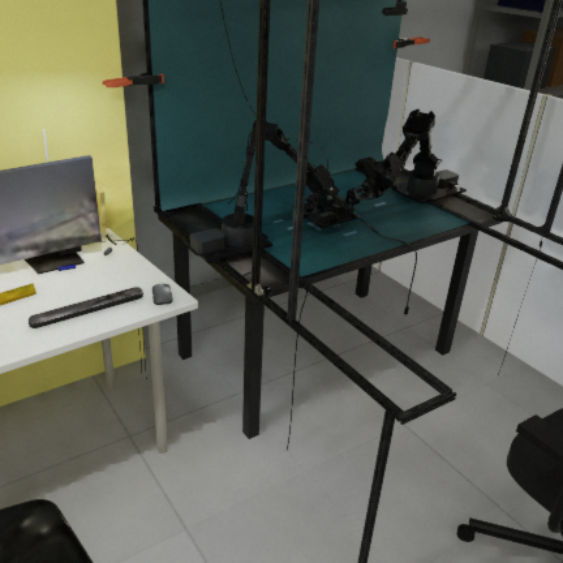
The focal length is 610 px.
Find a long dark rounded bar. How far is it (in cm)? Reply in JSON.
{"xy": [136, 291], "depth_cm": 201.0}
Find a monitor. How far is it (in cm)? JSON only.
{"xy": [18, 207], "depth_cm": 205.0}
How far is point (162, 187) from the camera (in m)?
2.483
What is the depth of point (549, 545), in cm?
190.4
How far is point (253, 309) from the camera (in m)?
2.122
